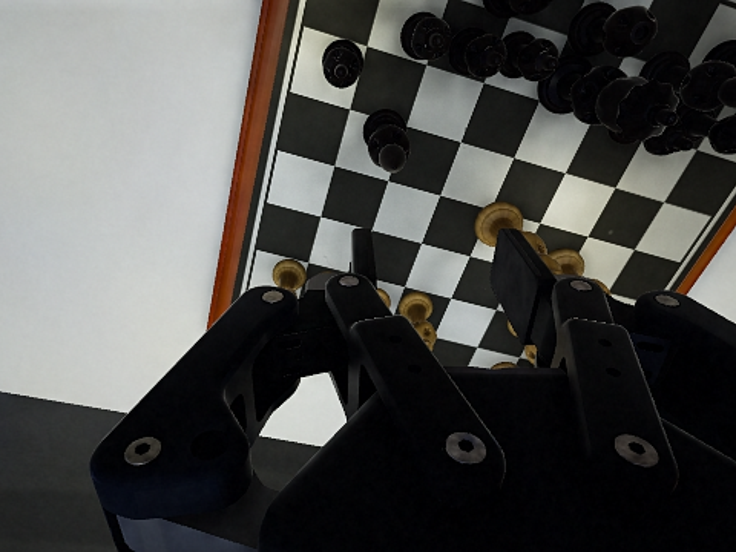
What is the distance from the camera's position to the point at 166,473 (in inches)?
2.74

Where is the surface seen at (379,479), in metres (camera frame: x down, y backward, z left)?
(0.031, -0.073, -0.002)

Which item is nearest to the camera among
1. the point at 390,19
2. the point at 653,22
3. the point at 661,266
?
the point at 653,22

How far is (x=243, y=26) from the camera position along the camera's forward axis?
307 mm

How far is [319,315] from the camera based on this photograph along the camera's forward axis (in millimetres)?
117

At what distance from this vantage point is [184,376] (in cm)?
8.8

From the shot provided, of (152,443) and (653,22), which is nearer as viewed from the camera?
(152,443)

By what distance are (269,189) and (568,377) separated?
0.935 ft

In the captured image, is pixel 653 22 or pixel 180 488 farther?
pixel 653 22

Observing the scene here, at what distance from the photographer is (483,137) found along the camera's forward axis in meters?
0.333

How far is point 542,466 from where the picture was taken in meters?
0.077

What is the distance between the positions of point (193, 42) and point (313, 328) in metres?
0.275

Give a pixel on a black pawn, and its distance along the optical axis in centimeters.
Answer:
(531, 57), 26.4 centimeters

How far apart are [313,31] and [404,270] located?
0.591 ft

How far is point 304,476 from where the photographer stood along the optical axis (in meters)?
0.073

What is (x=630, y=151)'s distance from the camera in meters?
0.341

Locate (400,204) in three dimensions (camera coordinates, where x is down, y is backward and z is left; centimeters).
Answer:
(-5.2, -35.4, -2.4)

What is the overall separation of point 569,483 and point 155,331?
1.332 ft
